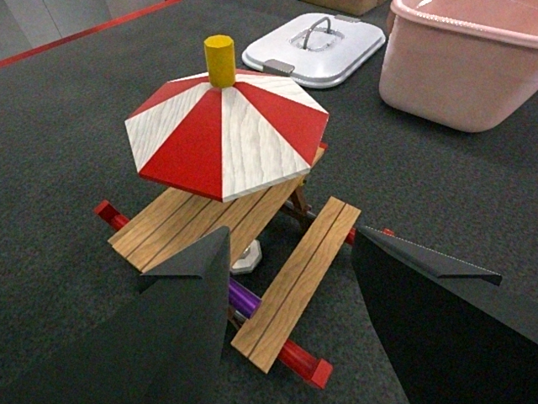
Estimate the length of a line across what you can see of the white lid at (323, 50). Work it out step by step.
Real span ≈ 26.1 cm
Opposite edges: (248, 46), (373, 53)
Apparent span = √((373 − 248)² + (53 − 46)²) = 125 px
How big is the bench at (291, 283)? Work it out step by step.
Real span ≈ 16.2 cm
Opposite edges: (248, 359), (340, 200)
Apparent span = √((340 − 248)² + (359 − 200)²) = 184 px
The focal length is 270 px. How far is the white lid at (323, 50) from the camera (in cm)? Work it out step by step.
Distance = focal length × real span ÷ apparent span = 270 × 26.1 ÷ 125 = 56.4 cm
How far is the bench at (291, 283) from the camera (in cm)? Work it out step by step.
Distance = focal length × real span ÷ apparent span = 270 × 16.2 ÷ 184 = 23.8 cm
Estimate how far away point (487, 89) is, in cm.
34.8
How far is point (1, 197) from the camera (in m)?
0.361
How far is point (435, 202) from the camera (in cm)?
33.8
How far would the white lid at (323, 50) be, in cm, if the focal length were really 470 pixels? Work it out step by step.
Distance = focal length × real span ÷ apparent span = 470 × 26.1 ÷ 125 = 98.1 cm
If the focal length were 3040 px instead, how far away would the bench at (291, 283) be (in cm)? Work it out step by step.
Distance = focal length × real span ÷ apparent span = 3040 × 16.2 ÷ 184 = 267.7 cm
